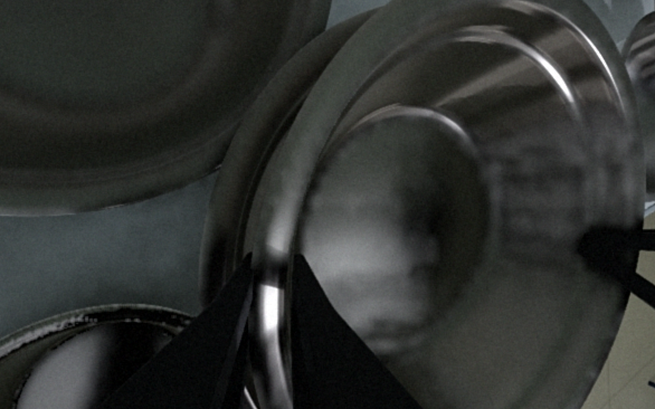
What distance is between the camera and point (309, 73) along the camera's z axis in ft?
0.410

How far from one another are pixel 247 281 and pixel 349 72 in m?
0.070

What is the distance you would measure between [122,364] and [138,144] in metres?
0.119

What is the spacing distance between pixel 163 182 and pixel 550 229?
0.805 ft

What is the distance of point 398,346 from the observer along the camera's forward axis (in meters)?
0.222

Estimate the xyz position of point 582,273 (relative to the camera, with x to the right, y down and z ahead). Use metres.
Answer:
(0.162, 0.044, 0.227)

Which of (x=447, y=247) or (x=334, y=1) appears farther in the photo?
(x=447, y=247)

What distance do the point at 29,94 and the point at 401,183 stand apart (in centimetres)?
19.9

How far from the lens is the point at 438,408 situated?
199 millimetres

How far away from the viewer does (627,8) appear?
38.2 cm

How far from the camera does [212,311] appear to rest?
7.0 centimetres

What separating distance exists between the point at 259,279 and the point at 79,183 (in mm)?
72

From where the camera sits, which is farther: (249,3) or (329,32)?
(249,3)

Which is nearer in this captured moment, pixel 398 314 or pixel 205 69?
pixel 205 69

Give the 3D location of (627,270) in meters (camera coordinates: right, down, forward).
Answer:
(0.174, 0.039, 0.210)

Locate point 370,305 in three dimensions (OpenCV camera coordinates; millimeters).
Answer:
(25, 64, 206)

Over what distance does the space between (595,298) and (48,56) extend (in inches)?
13.16

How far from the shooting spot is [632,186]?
0.209 metres

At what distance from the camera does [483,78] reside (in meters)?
0.187

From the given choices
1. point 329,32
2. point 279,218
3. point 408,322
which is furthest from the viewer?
point 408,322

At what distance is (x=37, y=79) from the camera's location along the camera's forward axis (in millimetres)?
130

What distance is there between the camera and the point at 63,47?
13.4cm

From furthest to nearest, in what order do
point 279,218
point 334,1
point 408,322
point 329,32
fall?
1. point 408,322
2. point 334,1
3. point 329,32
4. point 279,218
